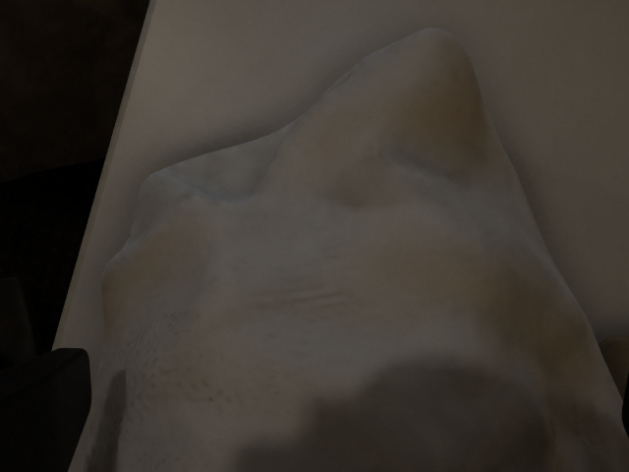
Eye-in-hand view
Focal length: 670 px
1. Can you tell how far the spot at (259, 287) is from the camera (inches)?
4.4 in
2. Find the distance between the spot at (589, 52) and the camera. Use inches.
7.2 in
3. Given the spot at (234, 34) and the spot at (509, 417), return the one farther from the camera.
The spot at (234, 34)
4. Based on this photo, what's the distance between the spot at (589, 52) and the spot at (394, 412) (inches)?
5.0 in
5. depth of the spot at (394, 412)
Use inches.
4.1 in
6. How far from the camera would you say the spot at (456, 76) is (inches)?
5.3 in
